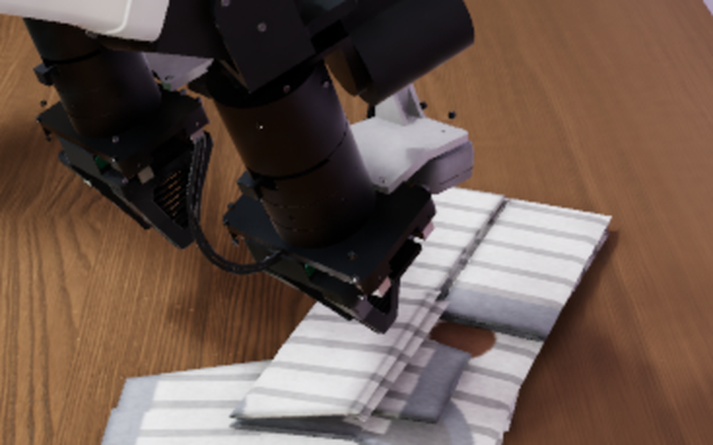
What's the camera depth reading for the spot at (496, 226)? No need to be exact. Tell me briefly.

93 cm or so.

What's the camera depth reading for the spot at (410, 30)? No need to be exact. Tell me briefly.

62 cm or so.

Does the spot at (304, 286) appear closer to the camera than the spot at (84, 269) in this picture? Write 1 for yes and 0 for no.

1

